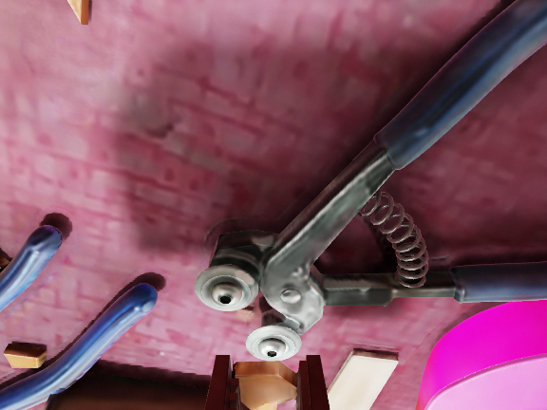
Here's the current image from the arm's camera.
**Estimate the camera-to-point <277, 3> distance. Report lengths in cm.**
9 cm

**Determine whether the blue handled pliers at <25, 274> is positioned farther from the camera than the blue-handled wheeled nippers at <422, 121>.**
Yep

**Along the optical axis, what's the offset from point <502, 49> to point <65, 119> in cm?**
2 cm

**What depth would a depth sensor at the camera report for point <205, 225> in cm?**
13 cm

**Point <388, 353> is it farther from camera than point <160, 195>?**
Yep

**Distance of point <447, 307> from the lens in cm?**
16 cm

